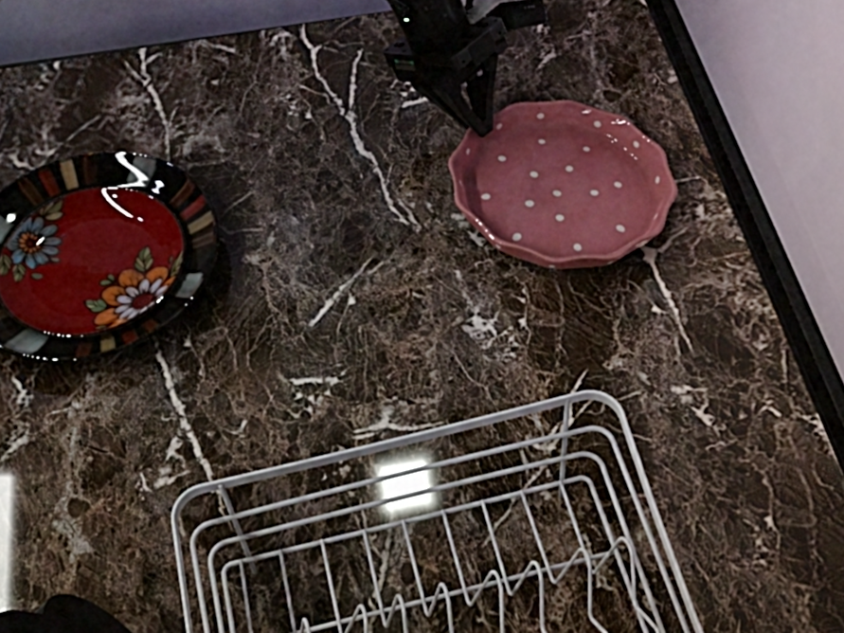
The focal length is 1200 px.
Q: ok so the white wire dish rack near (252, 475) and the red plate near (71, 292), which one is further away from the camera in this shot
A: the red plate
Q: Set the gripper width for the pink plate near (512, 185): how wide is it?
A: approximately 193 mm
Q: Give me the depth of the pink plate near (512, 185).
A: approximately 1056 mm
